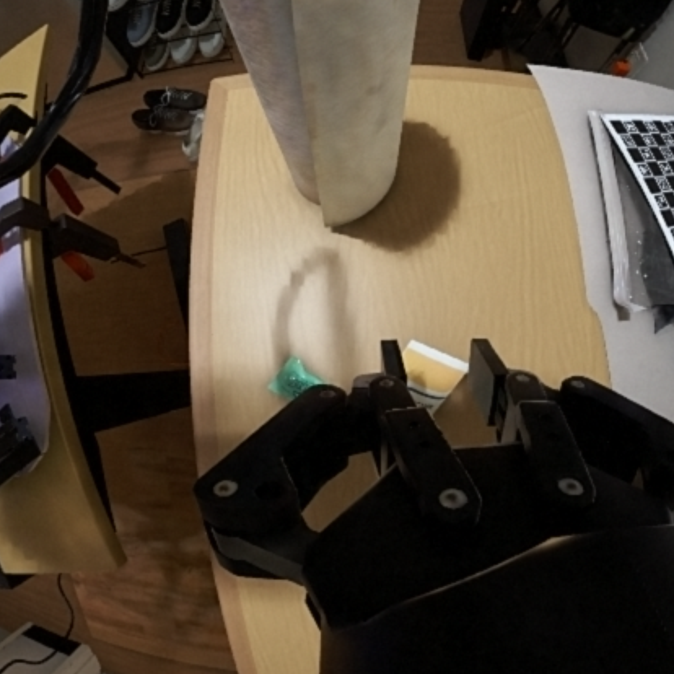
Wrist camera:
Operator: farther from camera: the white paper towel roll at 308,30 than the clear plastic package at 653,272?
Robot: no
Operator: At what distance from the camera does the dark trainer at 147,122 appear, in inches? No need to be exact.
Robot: Its depth is about 44in.
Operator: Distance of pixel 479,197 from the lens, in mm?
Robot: Around 347mm.
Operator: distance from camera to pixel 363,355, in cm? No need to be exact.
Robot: That's 35cm.
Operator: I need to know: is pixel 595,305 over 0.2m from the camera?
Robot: yes
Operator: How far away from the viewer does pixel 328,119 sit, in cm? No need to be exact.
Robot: The camera is 18cm from pixel 328,119.
